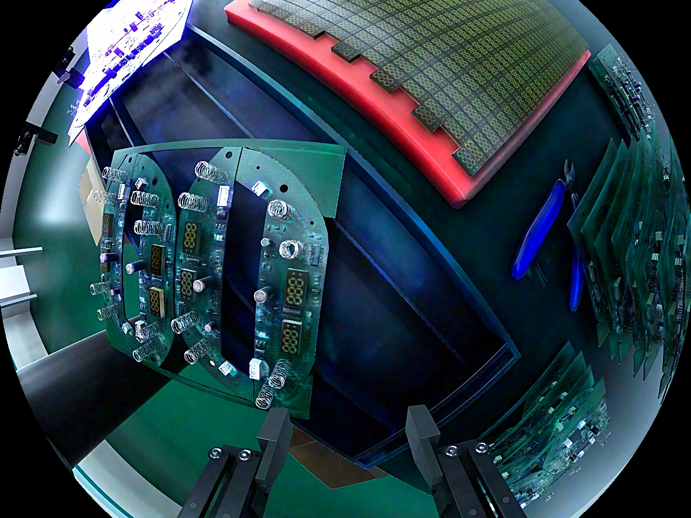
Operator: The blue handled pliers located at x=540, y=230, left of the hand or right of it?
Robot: Going by the photo, right.
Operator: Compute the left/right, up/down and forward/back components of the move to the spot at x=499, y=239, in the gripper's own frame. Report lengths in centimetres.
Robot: You'd move 12cm right, 8cm up and 9cm forward.
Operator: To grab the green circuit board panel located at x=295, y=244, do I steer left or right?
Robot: Left, I think.
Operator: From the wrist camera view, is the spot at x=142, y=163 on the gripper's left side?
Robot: Yes.
